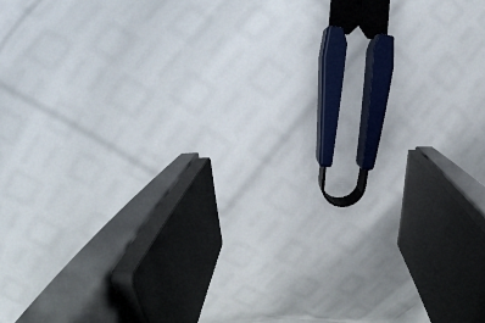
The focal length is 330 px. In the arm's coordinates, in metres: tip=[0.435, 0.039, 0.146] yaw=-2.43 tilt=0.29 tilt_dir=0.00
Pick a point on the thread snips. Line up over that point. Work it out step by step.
Thread snips: pixel (363, 11)
Going straight down, the gripper lands at: (338, 156)
Gap right in the picture ~ 0.013 m
Gap up in the picture ~ 0.058 m
Picture right, in the arm's axes = (cos(yaw), sin(yaw)) = (cos(-2.43), sin(-2.43)) = (-0.757, -0.653)
Picture up, in the arm's axes = (-sin(yaw), cos(yaw)) = (0.653, -0.757)
Move = gap right * picture right + gap up * picture up = 0.013 * (-0.757, -0.653) + 0.058 * (0.653, -0.757) = (0.028, -0.052) m
Goal = tip + move = (0.435, 0.039) + (0.028, -0.052) = (0.463, -0.013) m
Distance to move = sqrt(0.028**2 + (-0.052)**2) = 0.059 m
Lined up before moving (within 0.02 m)? 0.059 >= 0.02, so no
